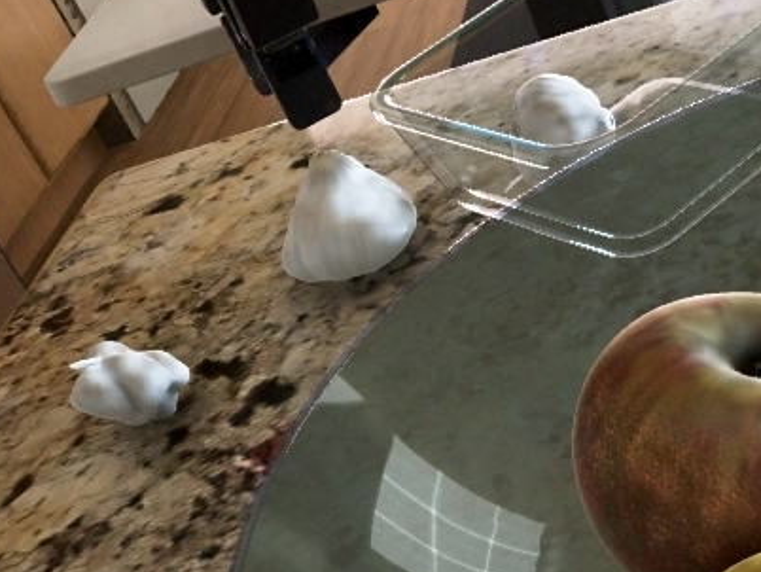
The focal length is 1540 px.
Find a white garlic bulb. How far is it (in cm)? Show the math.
Location: (356, 218)
Edge pixels: (293, 207), (406, 244)
Span in the image = sqrt((406 - 293)^2 + (244 - 207)^2) = 119 px
Actual span ≈ 5.0 cm
Depth = focal length * actual span / span in the image = 1540 * 5.0 / 119 = 64.7 cm
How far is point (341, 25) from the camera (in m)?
0.993
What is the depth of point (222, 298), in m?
0.677
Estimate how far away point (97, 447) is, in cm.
60.8
